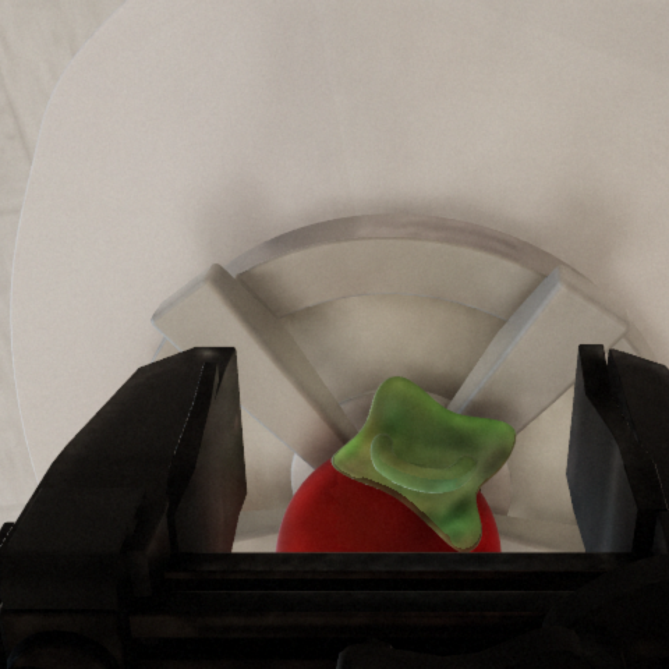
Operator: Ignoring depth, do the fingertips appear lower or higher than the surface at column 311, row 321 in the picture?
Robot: In the picture, the fingertips appear lower than the surface at column 311, row 321.
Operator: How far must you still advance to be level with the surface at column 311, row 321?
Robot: 3 in.
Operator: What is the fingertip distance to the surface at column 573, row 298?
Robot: Distance is 2 in.
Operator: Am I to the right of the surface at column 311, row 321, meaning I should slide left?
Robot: Yes
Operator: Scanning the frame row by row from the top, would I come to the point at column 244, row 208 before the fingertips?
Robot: Yes.
